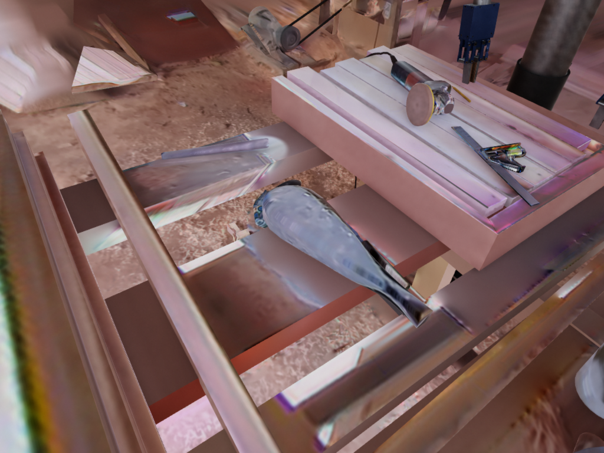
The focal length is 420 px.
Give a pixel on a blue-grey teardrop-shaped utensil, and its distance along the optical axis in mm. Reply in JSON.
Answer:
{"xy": [319, 229], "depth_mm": 860}

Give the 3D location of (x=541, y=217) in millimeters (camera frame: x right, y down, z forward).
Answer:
(518, -18, 908)

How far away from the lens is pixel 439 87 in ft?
3.48

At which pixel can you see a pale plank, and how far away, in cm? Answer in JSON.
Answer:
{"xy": [373, 77], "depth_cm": 123.5}

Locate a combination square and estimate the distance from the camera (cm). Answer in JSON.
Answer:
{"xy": [493, 160], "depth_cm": 95.3}

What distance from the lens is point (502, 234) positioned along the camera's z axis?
0.81 metres

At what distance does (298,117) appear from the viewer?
1187 mm

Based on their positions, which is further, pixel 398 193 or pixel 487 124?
pixel 487 124

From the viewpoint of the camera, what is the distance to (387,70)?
1.27m

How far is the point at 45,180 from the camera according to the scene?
93.5 cm

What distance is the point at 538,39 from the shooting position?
1255 millimetres

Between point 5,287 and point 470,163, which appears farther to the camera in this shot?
point 470,163

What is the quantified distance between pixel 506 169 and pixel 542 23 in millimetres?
594

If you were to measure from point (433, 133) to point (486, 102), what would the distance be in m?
0.24

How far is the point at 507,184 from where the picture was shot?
914 millimetres

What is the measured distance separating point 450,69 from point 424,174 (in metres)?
0.54

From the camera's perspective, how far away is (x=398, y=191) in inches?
38.21

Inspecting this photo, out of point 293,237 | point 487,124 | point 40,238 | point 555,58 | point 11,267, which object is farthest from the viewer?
point 555,58

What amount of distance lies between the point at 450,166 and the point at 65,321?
801 millimetres

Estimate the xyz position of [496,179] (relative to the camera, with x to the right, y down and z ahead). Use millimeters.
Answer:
(429, -104, 925)

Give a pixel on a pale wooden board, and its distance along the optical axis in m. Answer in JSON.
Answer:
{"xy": [494, 97], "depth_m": 1.189}
